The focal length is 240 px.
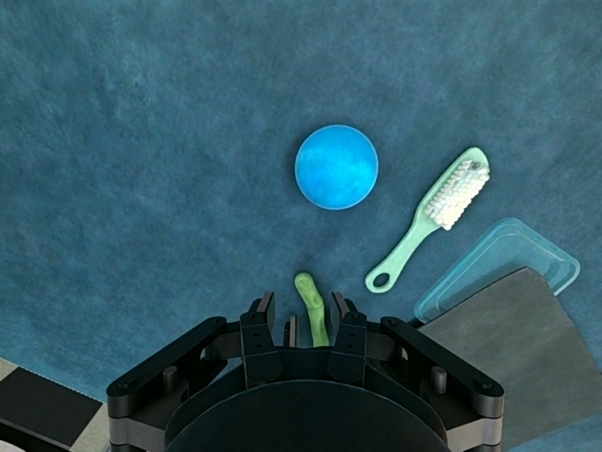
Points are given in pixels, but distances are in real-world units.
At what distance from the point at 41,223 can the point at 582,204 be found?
20.43 inches

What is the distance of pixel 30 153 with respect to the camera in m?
0.214

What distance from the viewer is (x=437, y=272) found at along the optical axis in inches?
10.08

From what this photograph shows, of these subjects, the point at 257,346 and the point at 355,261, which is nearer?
the point at 257,346

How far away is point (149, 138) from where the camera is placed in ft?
0.687

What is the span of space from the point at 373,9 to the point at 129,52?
0.187m

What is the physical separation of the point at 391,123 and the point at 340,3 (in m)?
0.094

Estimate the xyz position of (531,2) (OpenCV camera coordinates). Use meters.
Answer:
(0.167, -0.162, 0.177)

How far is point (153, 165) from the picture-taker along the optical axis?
217 millimetres

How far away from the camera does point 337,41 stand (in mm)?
185

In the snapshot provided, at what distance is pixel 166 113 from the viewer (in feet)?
0.664

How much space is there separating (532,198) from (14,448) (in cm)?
69.2

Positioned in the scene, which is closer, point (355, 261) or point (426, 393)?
point (426, 393)

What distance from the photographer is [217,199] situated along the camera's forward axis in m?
0.228

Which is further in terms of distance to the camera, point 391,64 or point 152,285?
point 152,285

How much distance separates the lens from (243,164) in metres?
0.217

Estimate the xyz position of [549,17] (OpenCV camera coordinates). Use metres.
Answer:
(0.184, -0.154, 0.180)
